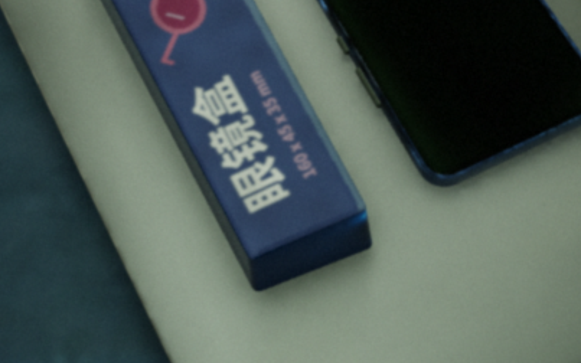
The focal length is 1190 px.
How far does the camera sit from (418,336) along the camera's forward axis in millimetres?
411

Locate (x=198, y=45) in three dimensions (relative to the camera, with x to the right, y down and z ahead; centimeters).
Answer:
(-3.2, -4.8, 41.8)

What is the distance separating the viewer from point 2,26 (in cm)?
48.4

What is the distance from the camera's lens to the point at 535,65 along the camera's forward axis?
0.442m

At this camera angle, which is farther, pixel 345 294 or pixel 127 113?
pixel 127 113

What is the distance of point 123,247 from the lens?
0.428 metres

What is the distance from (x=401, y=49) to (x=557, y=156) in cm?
7.0

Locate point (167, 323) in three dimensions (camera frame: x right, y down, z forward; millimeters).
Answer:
(-43, 50, 416)

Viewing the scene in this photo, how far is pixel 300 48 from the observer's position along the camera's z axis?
18.02 inches

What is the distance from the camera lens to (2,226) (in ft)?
1.472

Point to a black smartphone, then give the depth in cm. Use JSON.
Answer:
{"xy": [509, 95], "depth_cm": 43.7}

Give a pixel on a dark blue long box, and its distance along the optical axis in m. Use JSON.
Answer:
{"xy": [260, 120], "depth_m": 0.405}

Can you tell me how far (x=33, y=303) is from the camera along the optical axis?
43.6 cm

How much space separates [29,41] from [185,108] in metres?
0.092

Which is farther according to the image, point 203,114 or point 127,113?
point 127,113

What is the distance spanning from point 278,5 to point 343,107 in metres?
0.052

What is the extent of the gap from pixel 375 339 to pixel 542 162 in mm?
92

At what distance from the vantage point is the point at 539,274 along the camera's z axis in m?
0.419
